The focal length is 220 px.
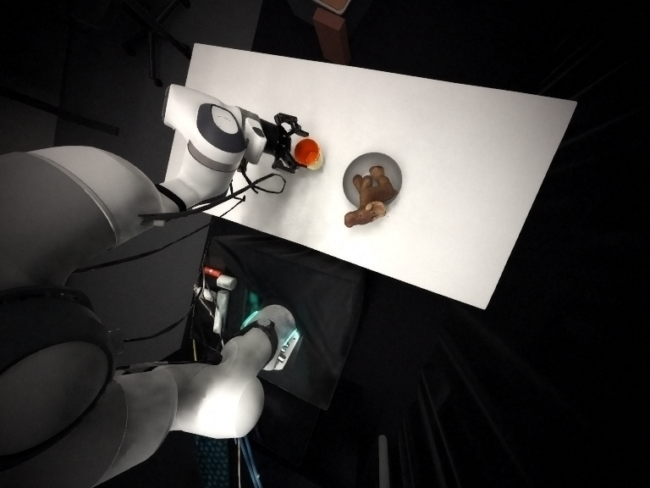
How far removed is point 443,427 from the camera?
0.99 m

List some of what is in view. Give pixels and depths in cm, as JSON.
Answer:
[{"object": "white cylinder", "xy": [223, 293], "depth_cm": 76.5}, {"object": "brown plush animal", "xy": [374, 196], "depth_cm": 61.9}, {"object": "orange cup", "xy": [304, 147], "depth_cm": 68.7}]

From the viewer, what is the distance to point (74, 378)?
0.16 m

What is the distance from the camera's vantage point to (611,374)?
0.49 metres

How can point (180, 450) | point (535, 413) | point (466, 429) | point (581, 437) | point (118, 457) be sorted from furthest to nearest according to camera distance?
1. point (180, 450)
2. point (466, 429)
3. point (535, 413)
4. point (581, 437)
5. point (118, 457)

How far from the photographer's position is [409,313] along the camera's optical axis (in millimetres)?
1424

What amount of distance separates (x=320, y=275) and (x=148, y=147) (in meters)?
2.00

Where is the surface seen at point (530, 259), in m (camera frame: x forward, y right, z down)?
(0.821, 0.768, 0.059)

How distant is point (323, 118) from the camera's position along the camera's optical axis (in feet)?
2.39

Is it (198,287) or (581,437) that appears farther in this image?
(198,287)

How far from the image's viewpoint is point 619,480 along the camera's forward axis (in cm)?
43.4

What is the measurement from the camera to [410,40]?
1320 millimetres

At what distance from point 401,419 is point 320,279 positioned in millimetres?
1416

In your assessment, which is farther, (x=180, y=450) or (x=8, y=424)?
(x=180, y=450)

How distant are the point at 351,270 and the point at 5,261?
803 mm

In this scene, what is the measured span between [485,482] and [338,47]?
2.04 meters

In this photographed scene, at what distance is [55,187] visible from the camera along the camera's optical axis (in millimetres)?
190

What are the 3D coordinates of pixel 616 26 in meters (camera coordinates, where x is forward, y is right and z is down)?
(0.806, 1.070, -0.797)
